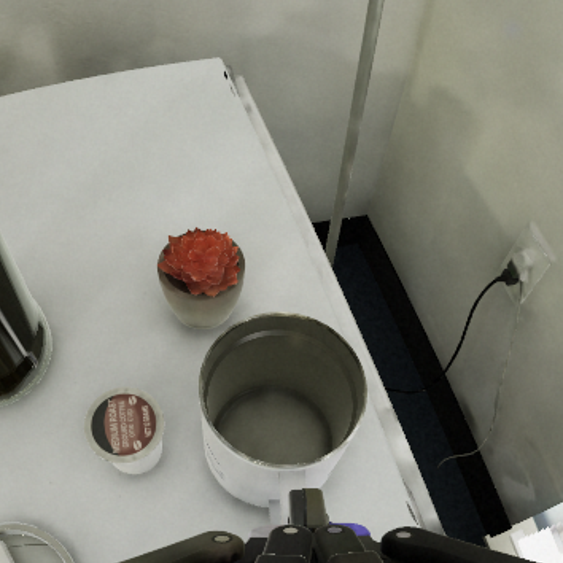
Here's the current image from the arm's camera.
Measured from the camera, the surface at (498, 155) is 773 millimetres away.
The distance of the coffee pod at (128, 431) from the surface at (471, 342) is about 765 millimetres.
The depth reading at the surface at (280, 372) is 364 millimetres.
